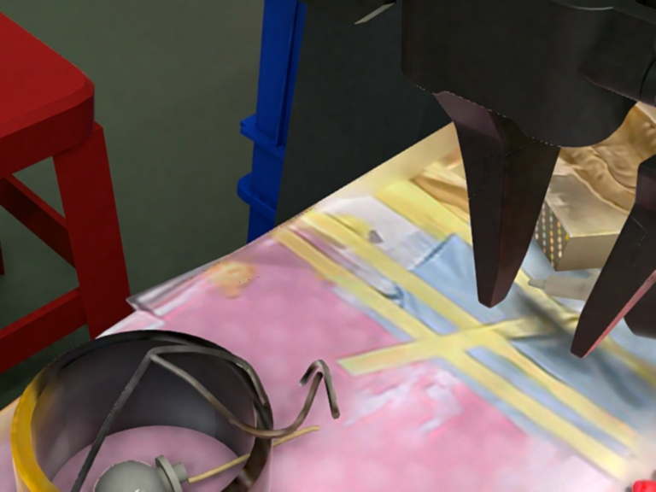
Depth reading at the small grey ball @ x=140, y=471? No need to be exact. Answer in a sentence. The distance between the camera and the small grey ball @ x=140, y=471 comes out to 0.34 m.
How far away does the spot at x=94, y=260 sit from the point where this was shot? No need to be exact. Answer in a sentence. The distance between the lens and the spot at x=94, y=260 is 1.09 m.
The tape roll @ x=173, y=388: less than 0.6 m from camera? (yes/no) Yes.
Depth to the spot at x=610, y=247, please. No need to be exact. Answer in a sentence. The camera is separated from the spot at x=610, y=247 by 0.47 m.
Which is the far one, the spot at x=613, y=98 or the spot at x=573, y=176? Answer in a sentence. In terms of distance to the camera, between the spot at x=613, y=98 and the spot at x=573, y=176 the larger belongs to the spot at x=573, y=176.
